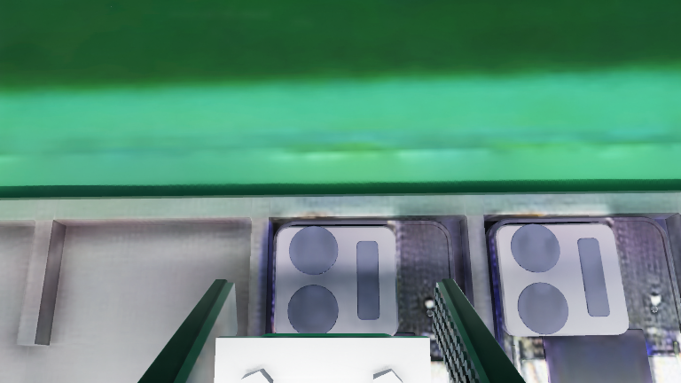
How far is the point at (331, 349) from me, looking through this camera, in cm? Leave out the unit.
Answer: 6.1
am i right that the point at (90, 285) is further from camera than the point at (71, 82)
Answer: No.
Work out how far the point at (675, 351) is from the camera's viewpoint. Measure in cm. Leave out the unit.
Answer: 19.4
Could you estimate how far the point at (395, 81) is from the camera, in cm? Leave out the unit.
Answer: 25.8
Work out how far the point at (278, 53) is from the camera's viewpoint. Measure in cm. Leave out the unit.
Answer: 26.2
